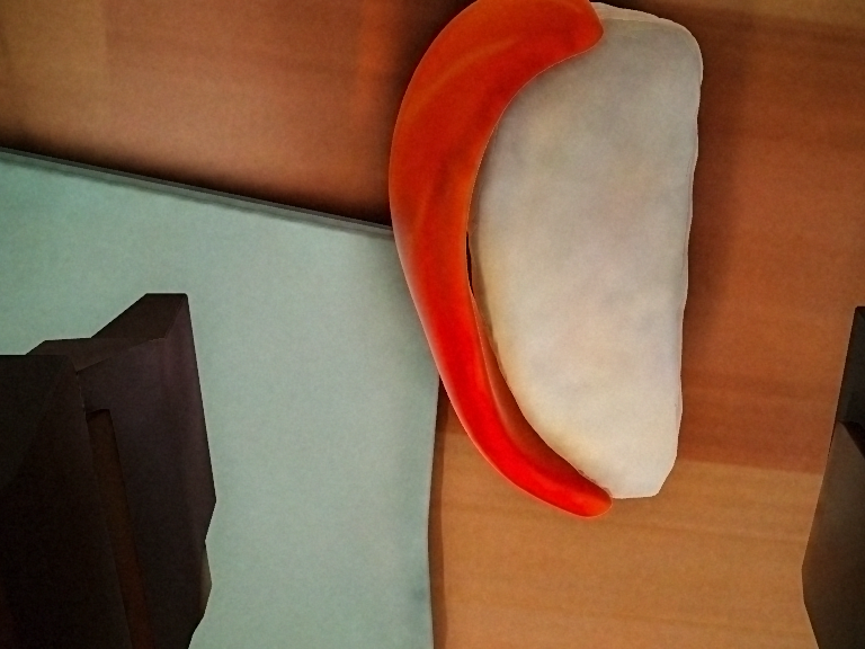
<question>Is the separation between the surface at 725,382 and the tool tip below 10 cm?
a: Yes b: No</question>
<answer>a: Yes</answer>
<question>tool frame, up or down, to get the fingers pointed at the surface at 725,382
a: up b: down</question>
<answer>b: down</answer>
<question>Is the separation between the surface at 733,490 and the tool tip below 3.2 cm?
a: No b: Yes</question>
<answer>a: No</answer>
